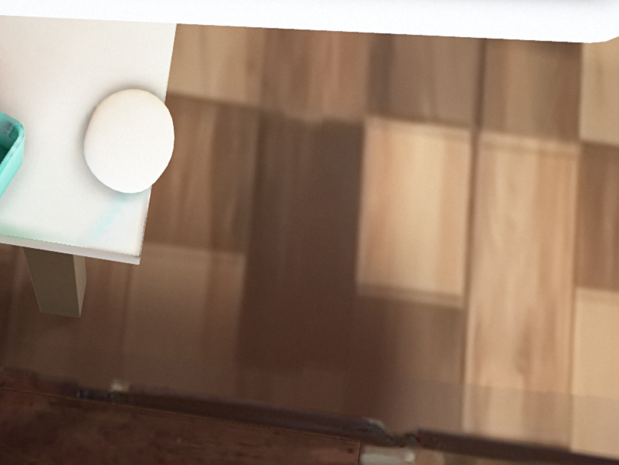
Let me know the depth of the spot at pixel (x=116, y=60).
0.65 m
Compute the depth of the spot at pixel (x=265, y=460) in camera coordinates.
1.38 m
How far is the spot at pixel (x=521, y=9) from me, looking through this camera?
0.25 m
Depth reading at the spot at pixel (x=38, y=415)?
1.35 m
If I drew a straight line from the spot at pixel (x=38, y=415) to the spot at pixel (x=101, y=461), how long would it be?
0.08 m
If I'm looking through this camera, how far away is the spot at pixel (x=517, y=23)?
0.26 m
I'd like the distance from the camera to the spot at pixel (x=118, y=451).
1.36 m
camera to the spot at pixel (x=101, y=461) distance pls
1.35 m
